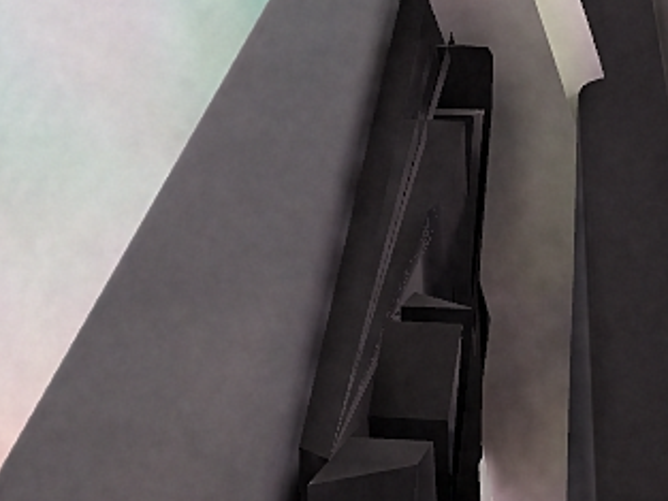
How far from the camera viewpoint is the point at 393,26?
7.0 centimetres

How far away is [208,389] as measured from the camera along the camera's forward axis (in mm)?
44

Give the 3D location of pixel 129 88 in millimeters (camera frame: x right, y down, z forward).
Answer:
(-14, -11, 130)

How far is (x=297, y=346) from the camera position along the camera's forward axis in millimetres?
46

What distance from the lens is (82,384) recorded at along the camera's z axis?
45mm

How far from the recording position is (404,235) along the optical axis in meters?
0.05

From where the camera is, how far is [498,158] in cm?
6.6

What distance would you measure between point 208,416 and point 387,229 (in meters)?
0.01

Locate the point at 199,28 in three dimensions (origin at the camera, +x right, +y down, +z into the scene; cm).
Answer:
(-0.9, -1.4, 12.3)

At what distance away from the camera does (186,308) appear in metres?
0.05

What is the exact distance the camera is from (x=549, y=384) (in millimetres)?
68

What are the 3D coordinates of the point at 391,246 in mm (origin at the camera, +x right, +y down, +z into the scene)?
(2, 0, 51)

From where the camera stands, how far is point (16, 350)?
0.16m
